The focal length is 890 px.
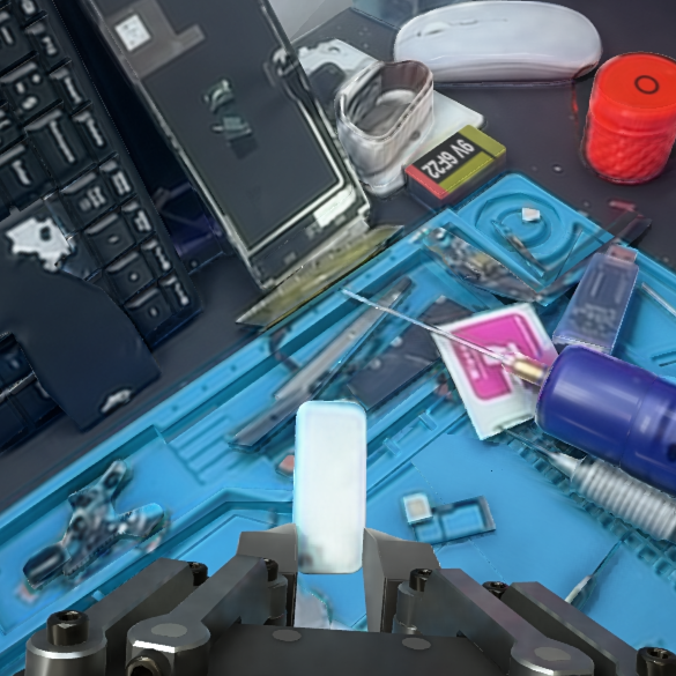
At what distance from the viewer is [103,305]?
0.37 m

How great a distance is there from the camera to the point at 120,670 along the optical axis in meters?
0.12

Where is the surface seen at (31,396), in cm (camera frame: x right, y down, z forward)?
(-12.7, 2.4, 36.6)

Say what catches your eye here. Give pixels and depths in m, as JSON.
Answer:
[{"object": "translucent usb meter", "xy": [602, 313], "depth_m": 0.367}, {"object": "black flat sheet", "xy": [82, 346], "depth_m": 0.364}, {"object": "white mouse", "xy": [555, 32], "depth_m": 0.477}, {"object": "white rounded block", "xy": [343, 444], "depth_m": 0.233}, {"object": "red knurled cylinder", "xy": [623, 119], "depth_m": 0.406}]

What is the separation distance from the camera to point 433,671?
0.13 meters

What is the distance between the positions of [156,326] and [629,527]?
0.21m

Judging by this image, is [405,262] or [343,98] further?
[343,98]

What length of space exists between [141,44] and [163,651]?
30.4cm

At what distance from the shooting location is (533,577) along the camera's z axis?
0.32 meters

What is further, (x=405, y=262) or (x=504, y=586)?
(x=405, y=262)

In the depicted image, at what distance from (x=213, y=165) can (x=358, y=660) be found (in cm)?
29.0

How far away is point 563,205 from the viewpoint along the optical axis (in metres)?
0.42

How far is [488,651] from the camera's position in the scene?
5.23 inches

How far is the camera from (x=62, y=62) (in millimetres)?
335

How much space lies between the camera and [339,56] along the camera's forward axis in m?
0.51

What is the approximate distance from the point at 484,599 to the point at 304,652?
0.03m

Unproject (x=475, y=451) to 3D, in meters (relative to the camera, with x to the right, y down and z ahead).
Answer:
(0.054, 0.044, 0.349)

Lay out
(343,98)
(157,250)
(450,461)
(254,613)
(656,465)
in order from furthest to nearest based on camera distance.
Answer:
(343,98), (157,250), (450,461), (656,465), (254,613)
